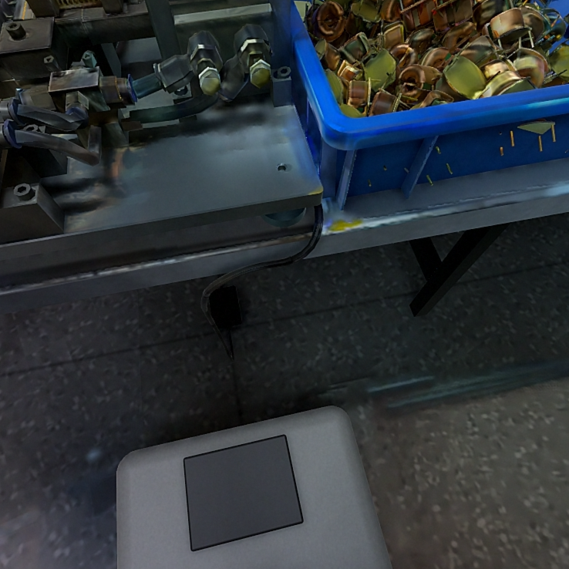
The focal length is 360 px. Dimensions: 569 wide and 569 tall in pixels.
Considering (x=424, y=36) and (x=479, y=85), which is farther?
(x=424, y=36)

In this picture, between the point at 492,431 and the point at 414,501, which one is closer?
the point at 414,501

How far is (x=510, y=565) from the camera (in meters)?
0.765

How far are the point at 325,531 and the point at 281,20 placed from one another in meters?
0.727

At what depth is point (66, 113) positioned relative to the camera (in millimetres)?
220

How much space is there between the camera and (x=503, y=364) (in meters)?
0.961

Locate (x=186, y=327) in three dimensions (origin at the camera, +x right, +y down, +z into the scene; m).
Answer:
(-0.272, 0.119, 1.009)

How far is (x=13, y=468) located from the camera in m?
0.848

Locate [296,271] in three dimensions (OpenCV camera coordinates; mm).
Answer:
(36, -41, 1091)

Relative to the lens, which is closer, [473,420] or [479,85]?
[479,85]

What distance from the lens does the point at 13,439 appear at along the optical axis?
0.877 meters

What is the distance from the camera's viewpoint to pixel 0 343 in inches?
38.87

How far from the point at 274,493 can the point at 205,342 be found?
0.446m

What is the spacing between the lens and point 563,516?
805mm

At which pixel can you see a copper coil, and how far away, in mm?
(421,18), 294 mm

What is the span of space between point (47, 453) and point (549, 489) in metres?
1.178

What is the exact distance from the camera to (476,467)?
84.9 cm

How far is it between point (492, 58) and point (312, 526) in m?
0.705
